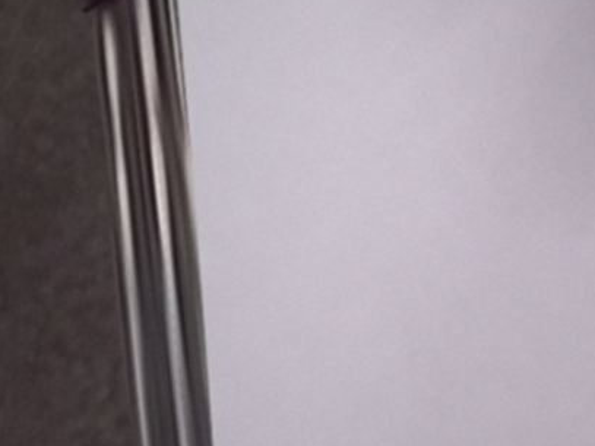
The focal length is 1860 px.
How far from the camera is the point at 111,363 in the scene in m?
1.385

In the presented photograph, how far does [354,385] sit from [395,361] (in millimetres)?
11

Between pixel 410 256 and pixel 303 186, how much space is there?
3.4cm

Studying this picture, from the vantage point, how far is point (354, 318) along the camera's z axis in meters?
0.347

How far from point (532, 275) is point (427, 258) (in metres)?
0.025

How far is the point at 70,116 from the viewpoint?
149.2 cm

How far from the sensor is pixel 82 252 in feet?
4.727

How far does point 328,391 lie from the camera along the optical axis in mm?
348

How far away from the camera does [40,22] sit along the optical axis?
1.552 meters

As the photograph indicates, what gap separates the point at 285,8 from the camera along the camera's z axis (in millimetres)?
382

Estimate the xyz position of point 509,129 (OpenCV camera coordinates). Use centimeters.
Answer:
(3.8, -1.7, 33.0)

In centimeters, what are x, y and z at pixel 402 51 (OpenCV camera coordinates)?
(2.0, -3.3, 35.4)

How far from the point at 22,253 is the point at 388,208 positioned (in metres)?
1.173

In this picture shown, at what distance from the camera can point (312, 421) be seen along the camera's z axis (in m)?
0.349

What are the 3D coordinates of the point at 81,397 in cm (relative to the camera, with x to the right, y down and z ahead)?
(-16.2, 13.0, 140.2)

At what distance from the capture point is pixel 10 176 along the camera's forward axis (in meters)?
1.532

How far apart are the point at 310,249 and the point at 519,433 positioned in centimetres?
6.6

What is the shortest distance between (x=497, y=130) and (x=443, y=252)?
0.079 ft
